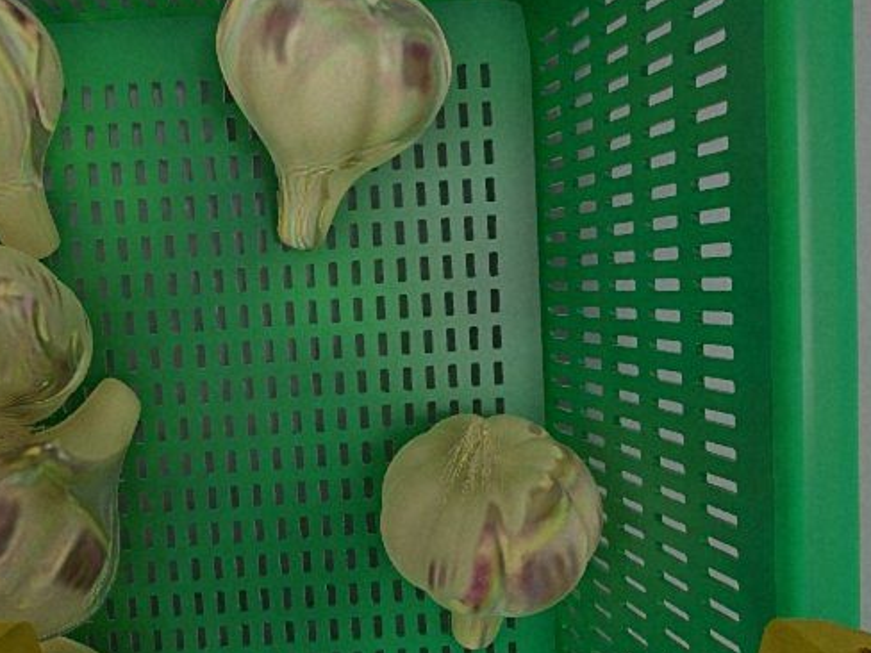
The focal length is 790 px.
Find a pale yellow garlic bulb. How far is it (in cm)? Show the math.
Position in the image: (377, 93)
Endpoints: (225, 3), (392, 157)
Size in the image = √((392 - 225)² + (157 - 3)²) = 227 px
True size ≈ 5.7 cm
Distance from the camera = focal length · true size / size in the image = 790 · 5.7 / 227 = 19.8 cm
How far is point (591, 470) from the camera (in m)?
0.232
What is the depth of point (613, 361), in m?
0.216
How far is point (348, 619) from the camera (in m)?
0.264
